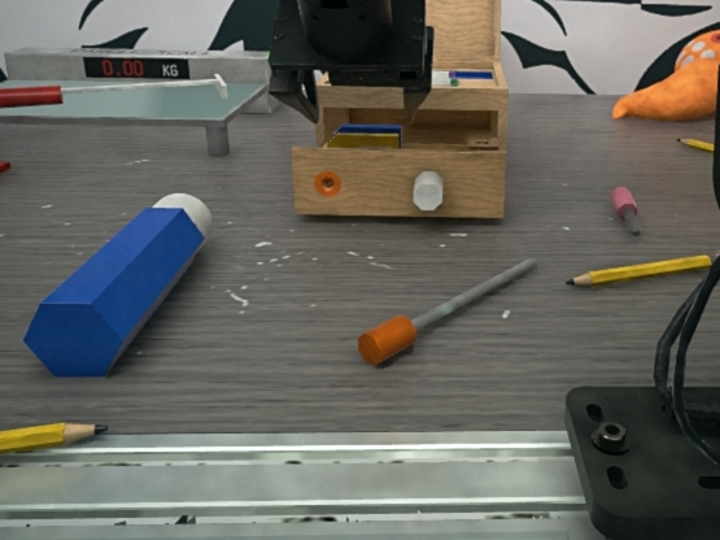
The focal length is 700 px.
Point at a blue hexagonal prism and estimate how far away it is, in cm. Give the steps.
Pixel: (131, 262)
Edge pixels: (83, 264), (150, 317)
Size in the image = √((150 − 83)² + (317 − 264)²) = 85 px
Physical size ≈ 4.5 cm
Distance from the camera = focal length × physical size / size in the image = 700 × 4.5 / 85 = 37.1 cm
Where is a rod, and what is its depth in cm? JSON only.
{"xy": [398, 336], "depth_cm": 34.9}
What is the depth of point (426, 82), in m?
0.460
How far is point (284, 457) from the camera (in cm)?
29.5
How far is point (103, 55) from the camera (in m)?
0.800
